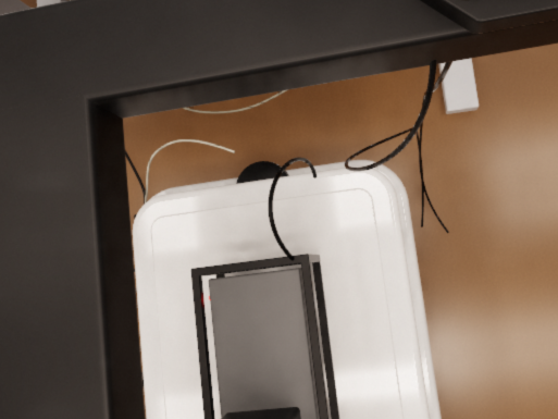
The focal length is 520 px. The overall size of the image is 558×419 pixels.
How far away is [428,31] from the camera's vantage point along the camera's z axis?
28.5 cm

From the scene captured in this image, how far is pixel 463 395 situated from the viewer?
111.2cm

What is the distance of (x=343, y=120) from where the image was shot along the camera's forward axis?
1223 millimetres

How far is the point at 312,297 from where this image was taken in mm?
729

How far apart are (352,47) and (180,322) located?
0.699 metres

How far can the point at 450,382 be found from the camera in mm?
1120

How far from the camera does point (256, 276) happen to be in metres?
0.767

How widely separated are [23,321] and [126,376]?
69 millimetres

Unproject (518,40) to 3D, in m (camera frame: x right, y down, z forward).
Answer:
(0.141, -0.099, 0.298)

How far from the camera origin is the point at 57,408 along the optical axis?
12.16 inches

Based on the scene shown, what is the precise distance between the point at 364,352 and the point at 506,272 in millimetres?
468

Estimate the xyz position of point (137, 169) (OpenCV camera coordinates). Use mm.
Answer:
(-352, -101, 1319)

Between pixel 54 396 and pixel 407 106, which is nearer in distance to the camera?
pixel 54 396

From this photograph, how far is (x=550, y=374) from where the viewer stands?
1.080m

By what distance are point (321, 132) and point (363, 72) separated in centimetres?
91.4

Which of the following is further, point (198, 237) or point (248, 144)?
point (248, 144)

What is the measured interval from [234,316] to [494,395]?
2.182ft

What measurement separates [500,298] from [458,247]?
140 millimetres

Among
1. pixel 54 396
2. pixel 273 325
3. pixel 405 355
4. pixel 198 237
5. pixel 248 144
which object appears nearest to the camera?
pixel 54 396

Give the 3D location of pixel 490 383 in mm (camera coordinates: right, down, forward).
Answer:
(452, 372, 1103)

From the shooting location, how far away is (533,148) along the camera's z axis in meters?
1.128

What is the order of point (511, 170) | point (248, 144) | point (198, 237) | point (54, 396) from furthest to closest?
point (248, 144), point (511, 170), point (198, 237), point (54, 396)
